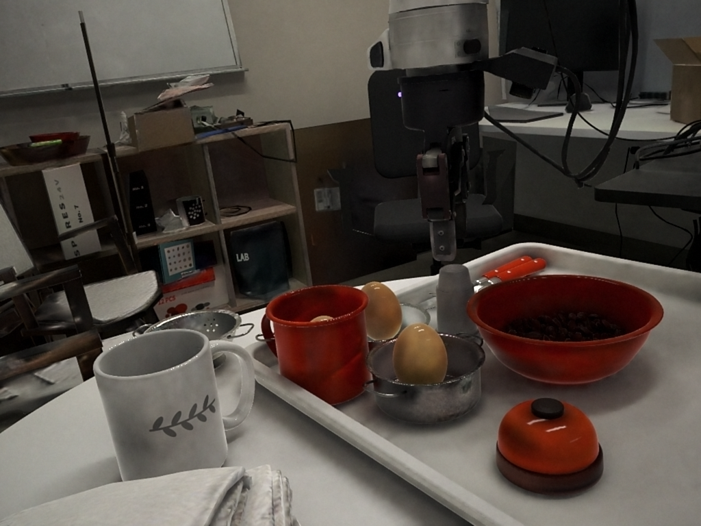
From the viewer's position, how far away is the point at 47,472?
1.627ft

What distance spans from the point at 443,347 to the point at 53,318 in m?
1.422

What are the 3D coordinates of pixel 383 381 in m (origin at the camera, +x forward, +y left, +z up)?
(0.500, -0.026, -0.094)

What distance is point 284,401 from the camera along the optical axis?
565 millimetres

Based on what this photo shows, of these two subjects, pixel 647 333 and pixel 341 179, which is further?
pixel 341 179

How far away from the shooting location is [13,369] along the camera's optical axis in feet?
3.444

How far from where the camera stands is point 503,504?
15.75 inches

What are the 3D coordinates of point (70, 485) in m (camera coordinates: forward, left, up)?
(0.476, 0.212, -0.169)

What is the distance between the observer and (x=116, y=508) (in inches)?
12.37

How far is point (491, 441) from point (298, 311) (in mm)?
213

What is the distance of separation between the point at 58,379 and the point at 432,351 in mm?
1180

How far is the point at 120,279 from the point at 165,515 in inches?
69.09

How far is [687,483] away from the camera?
0.401 m

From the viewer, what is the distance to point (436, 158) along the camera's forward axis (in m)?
0.535

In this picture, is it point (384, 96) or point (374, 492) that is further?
point (384, 96)

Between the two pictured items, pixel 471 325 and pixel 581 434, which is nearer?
pixel 581 434

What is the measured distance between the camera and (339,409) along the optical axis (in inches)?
20.95
